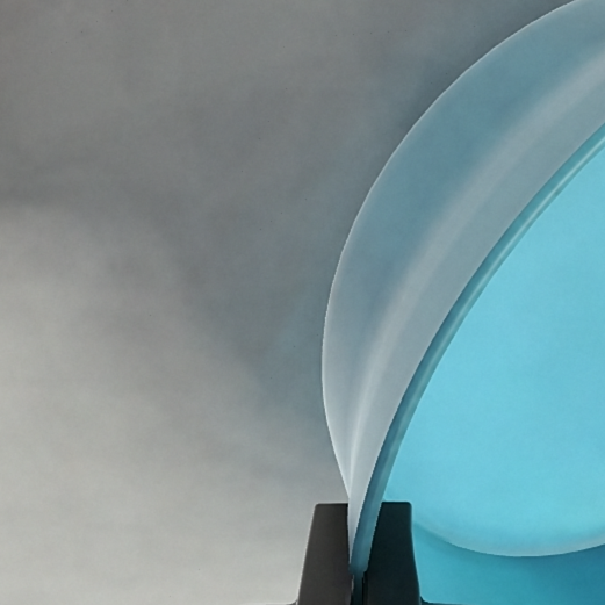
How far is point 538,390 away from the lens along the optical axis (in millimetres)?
269

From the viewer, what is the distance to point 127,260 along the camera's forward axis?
25.7 centimetres

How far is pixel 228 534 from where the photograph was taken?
29.7cm

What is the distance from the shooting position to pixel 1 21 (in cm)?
22.8

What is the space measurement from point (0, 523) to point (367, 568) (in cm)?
11.5

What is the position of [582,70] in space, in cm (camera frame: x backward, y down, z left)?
(-19.5, -3.3, -4.0)

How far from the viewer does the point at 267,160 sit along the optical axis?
0.844ft

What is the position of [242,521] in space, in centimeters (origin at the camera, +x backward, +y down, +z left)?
(-29.7, 4.7, 1.3)

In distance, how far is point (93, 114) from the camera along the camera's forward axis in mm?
241

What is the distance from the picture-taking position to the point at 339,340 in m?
0.228

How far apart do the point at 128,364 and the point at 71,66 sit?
61mm

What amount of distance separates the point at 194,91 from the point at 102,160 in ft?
0.067

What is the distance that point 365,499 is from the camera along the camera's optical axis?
176 mm

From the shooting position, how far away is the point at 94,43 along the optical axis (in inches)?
9.27

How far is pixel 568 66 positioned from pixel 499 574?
121 millimetres

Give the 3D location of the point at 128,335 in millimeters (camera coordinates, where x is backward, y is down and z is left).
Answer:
(-265, 6, 33)
